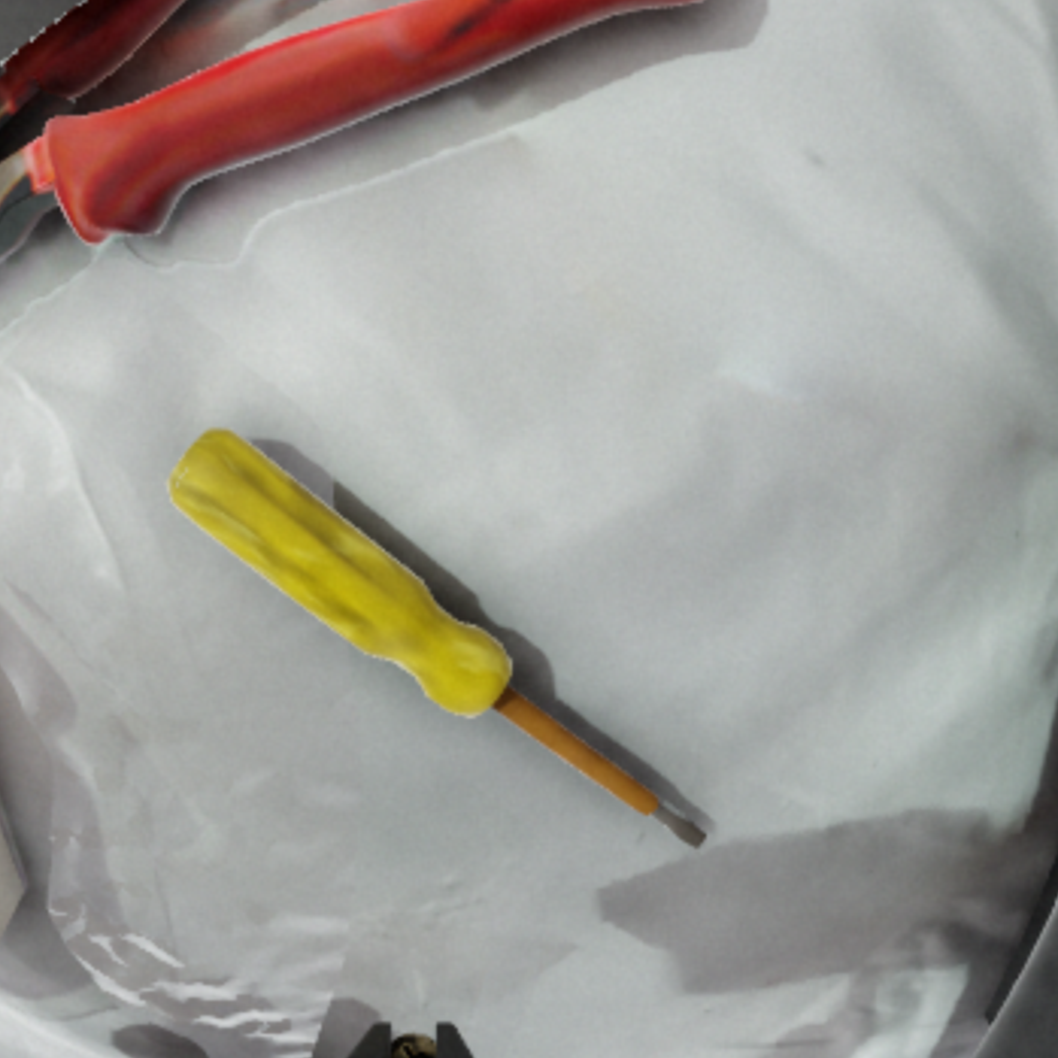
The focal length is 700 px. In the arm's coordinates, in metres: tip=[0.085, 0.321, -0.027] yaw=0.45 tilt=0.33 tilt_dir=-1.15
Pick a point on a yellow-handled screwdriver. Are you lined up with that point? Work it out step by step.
Yellow-handled screwdriver: at (219, 492)
Where the gripper would land: (422, 818)
Gap right in the picture ≈ -0.033 m
Gap up in the picture ≈ 0.089 m
Picture right, in the arm's axes = (cos(yaw), sin(yaw)) = (cos(0.45), sin(0.45)) = (0.900, 0.435)
Picture up, in the arm's axes = (-sin(yaw), cos(yaw)) = (-0.435, 0.900)
Move = gap right * picture right + gap up * picture up = -0.033 * (0.900, 0.435) + 0.089 * (-0.435, 0.900) = (-0.068, 0.066) m
Target = tip + move = (0.085, 0.321) + (-0.068, 0.066) = (0.017, 0.387) m
Length of the move = sqrt((-0.068)^2 + 0.066^2) = 0.095 m
Lined up (within 0.02 m)? 0.095 >= 0.02, so no
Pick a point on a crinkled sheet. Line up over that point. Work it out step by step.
Crinkled sheet: at (98, 565)
Where the gripper would land: (422, 818)
Gap right in the picture ≈ -0.062 m
Gap up in the picture ≈ 0.073 m
Picture right, in the arm's axes = (cos(yaw), sin(yaw)) = (cos(0.45), sin(0.45)) = (0.900, 0.435)
Picture up, in the arm's axes = (-sin(yaw), cos(yaw)) = (-0.435, 0.900)
Move = gap right * picture right + gap up * picture up = -0.062 * (0.900, 0.435) + 0.073 * (-0.435, 0.900) = (-0.088, 0.039) m
Target = tip + move = (0.085, 0.321) + (-0.088, 0.039) = (-0.003, 0.360) m
Length of the move = sqrt((-0.088)^2 + 0.039^2) = 0.096 m
Lined up before moving (within 0.02 m)? 0.096 >= 0.02, so no
